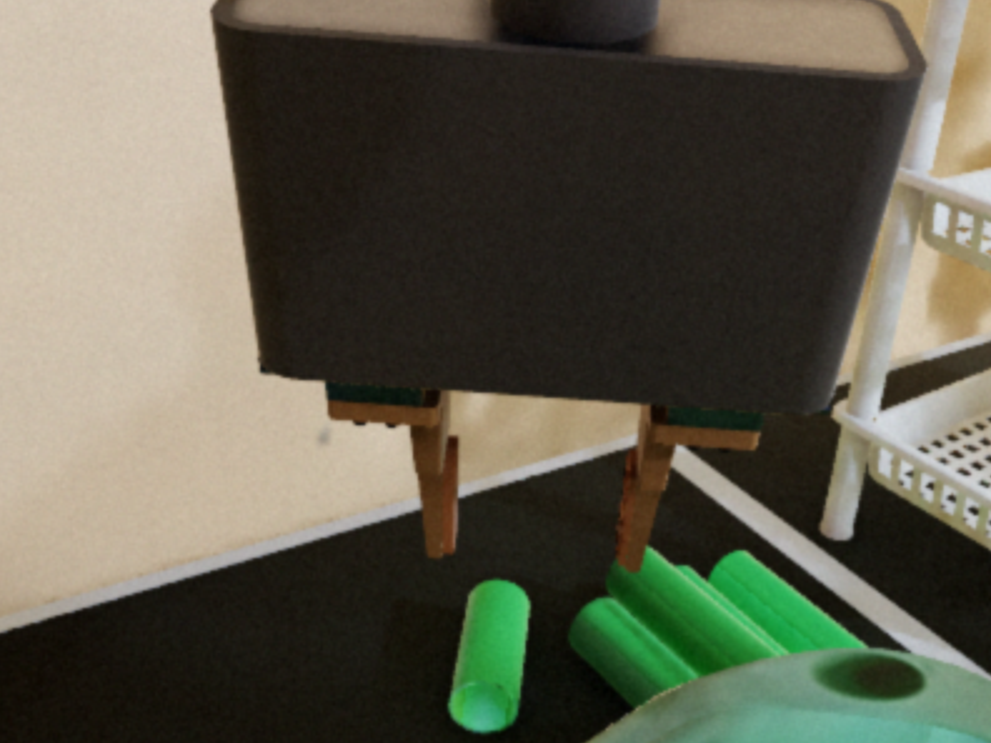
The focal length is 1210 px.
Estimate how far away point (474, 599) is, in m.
0.582
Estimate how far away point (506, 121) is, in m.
0.243
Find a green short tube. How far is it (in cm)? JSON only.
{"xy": [496, 666], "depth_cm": 53.4}
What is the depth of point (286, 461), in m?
0.667
